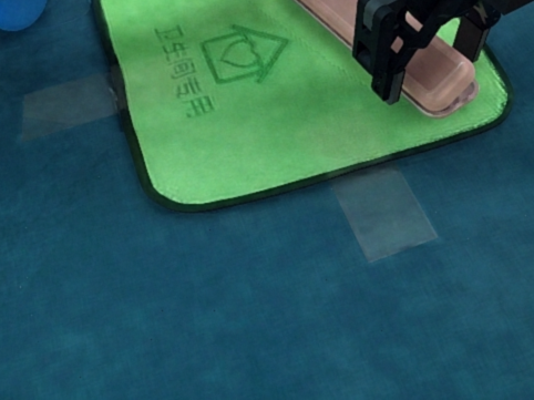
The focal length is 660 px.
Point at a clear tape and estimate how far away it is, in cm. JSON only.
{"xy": [380, 216], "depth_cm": 47.0}
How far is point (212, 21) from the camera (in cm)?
59.6
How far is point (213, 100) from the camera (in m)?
0.544
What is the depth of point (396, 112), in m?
0.515
